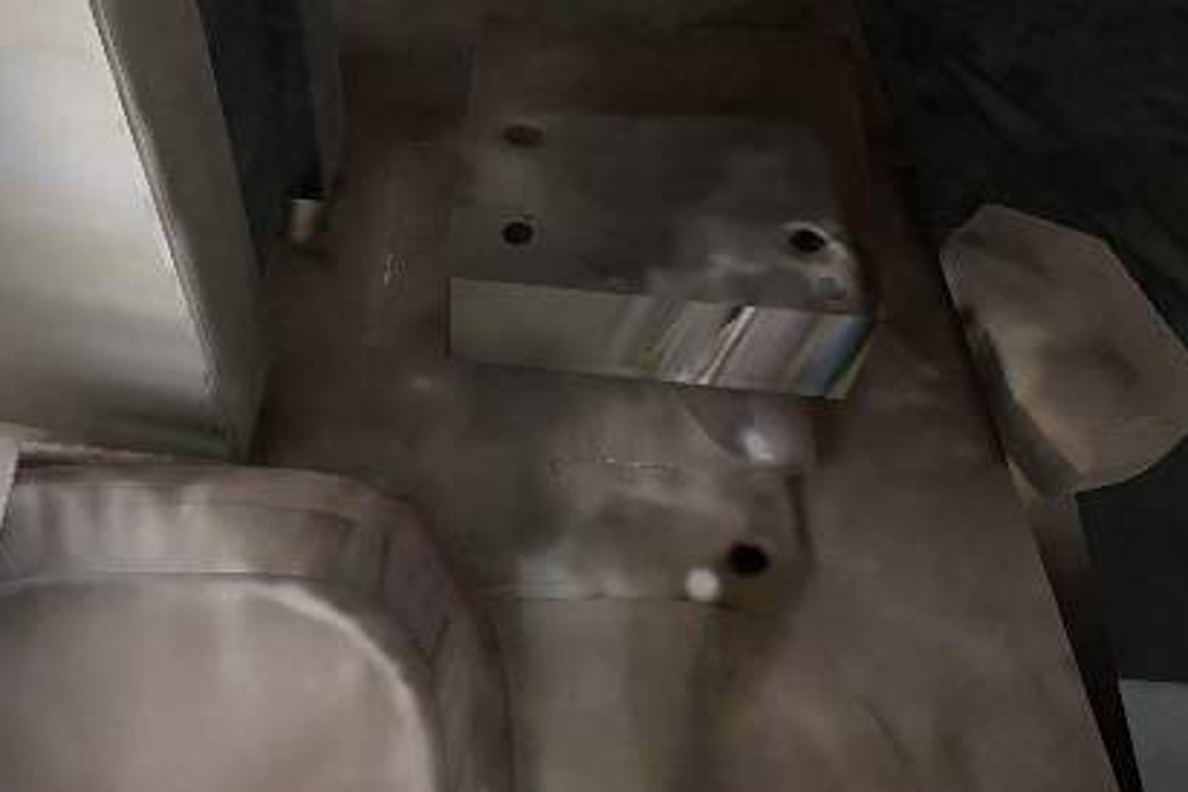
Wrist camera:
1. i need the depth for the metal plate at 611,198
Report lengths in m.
Looks like 0.282 m.
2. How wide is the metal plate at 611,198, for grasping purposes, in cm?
Roughly 11.3 cm.
